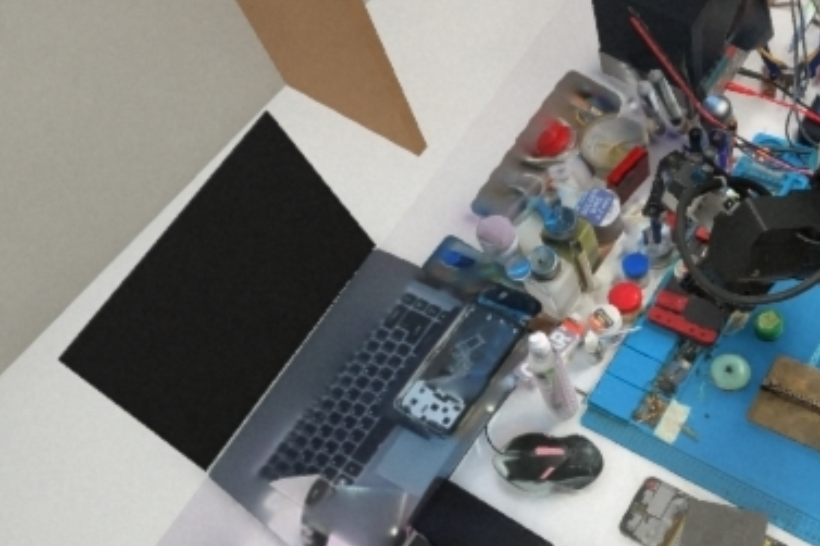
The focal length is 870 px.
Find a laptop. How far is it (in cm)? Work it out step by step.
Position in the image: (179, 342)
Opposite edges: (165, 229), (456, 467)
Span in pixels = √((456 − 165)² + (467 − 229)²) = 376 px
Physical span ≈ 42.4 cm
Distance = focal length × physical span / span in pixels = 870 × 42.4 / 376 = 98.1 cm
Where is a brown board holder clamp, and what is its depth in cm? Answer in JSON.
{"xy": [801, 401], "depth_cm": 89.8}
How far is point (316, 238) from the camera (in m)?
1.100
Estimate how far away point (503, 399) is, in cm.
101.1
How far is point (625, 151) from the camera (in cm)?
109.8
